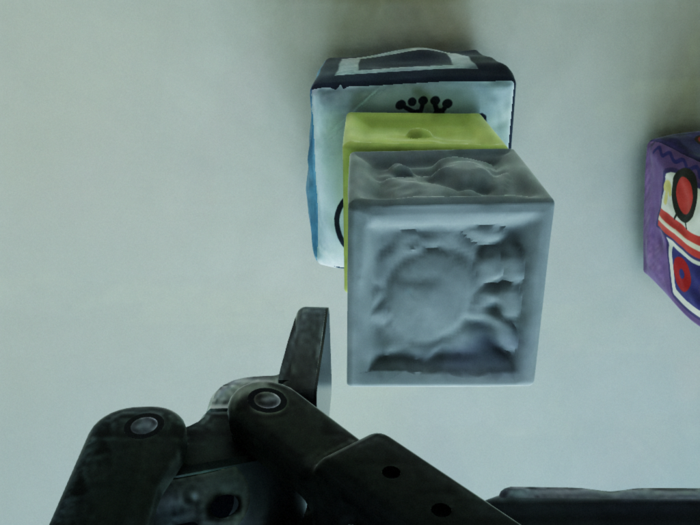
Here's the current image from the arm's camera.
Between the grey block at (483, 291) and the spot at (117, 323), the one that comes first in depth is the grey block at (483, 291).
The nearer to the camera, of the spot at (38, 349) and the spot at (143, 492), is the spot at (143, 492).
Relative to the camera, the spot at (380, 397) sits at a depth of 432 millimeters.
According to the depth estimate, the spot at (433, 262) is 193 millimeters from the camera.
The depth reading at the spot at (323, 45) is 355 millimeters.
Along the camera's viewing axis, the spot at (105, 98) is 366 millimeters out.
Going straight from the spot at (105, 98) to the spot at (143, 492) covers 307 millimeters.
